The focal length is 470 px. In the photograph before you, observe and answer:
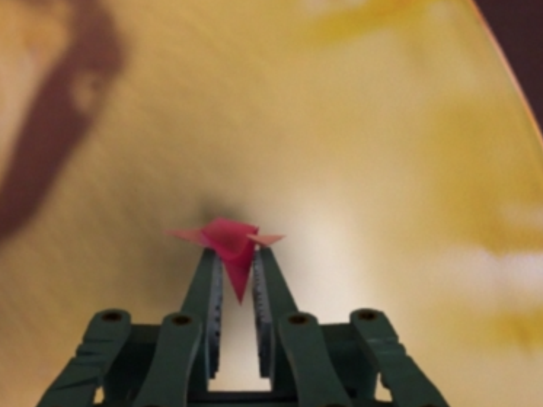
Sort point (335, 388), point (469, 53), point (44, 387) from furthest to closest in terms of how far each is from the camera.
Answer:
point (469, 53), point (44, 387), point (335, 388)

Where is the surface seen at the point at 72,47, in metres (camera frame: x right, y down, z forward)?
(-0.136, -0.105, 0.291)

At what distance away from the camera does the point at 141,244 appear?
0.286 meters

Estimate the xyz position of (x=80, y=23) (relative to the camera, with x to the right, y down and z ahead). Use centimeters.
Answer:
(-13.2, -12.3, 29.3)

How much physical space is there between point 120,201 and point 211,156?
0.212ft

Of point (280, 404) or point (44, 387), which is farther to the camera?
point (44, 387)

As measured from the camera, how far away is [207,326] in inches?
5.38

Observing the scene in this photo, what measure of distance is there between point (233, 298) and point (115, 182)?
0.339ft

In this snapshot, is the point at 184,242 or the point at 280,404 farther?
the point at 184,242

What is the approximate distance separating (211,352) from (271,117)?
184 mm

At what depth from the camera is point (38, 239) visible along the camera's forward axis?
0.283 m

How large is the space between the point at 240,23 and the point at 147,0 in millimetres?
68

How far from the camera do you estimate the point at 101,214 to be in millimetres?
286

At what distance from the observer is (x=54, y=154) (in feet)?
0.941

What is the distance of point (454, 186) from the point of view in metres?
0.297

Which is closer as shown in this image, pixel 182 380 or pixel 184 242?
pixel 182 380

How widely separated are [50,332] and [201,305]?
186mm

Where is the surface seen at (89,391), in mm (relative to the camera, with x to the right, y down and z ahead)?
(-38, 42, 92)

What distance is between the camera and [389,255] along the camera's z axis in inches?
11.52

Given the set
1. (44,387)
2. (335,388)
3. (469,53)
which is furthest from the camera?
(469,53)

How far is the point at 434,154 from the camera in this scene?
298mm

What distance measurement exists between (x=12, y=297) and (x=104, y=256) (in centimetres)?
7.3

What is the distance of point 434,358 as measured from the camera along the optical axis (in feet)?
0.952
